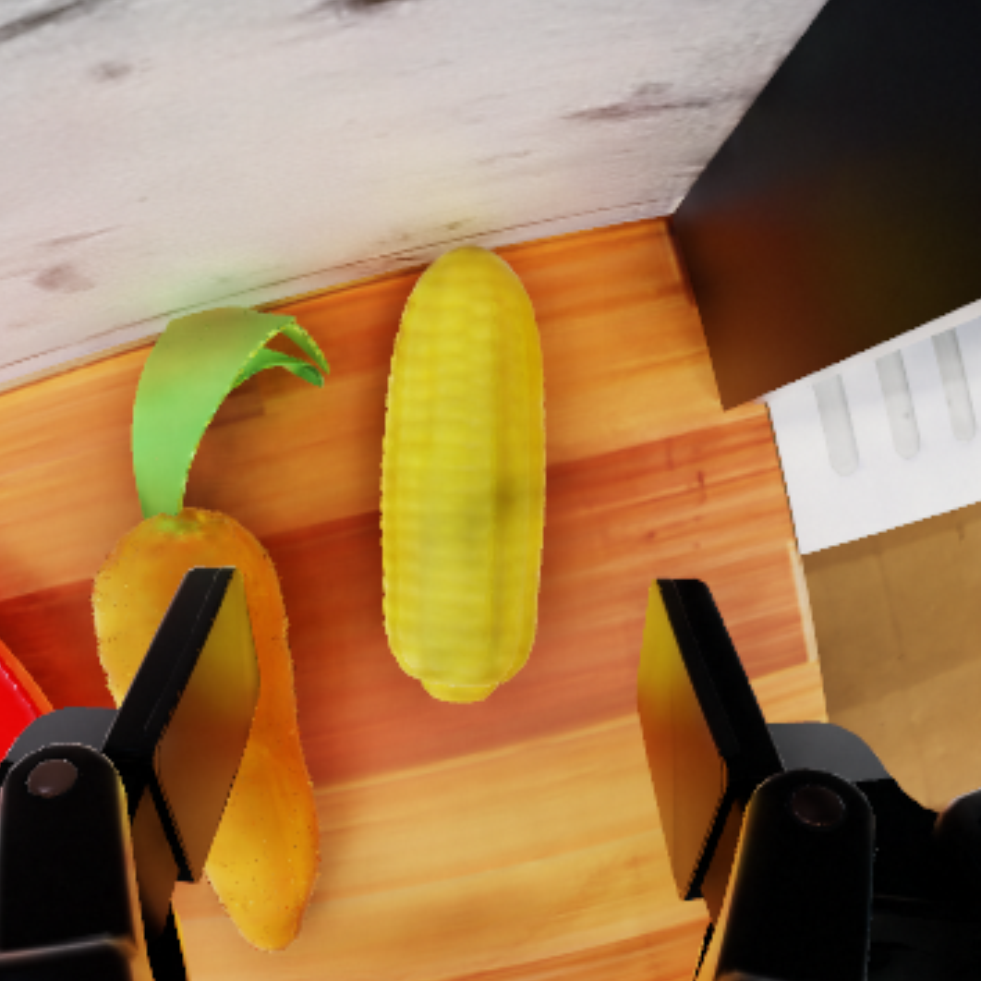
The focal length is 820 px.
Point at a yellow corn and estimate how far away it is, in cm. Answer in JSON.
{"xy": [478, 558], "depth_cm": 15.0}
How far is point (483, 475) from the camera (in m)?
0.150
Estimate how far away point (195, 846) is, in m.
0.082
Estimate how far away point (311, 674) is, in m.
0.181
